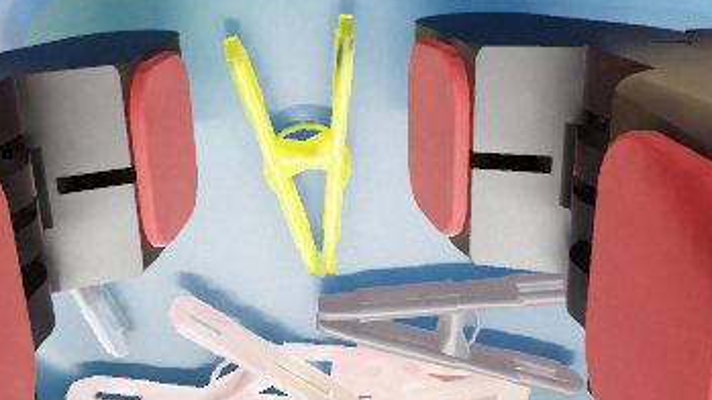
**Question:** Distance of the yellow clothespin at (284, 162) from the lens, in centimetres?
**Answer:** 19

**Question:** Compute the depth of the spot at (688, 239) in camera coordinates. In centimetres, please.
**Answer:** 7

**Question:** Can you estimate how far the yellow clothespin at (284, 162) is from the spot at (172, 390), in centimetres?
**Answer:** 8

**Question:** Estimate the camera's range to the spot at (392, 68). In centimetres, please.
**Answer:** 20

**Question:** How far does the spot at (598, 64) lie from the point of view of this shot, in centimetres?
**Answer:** 11

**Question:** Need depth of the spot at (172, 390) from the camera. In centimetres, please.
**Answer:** 22

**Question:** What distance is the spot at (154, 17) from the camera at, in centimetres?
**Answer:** 19

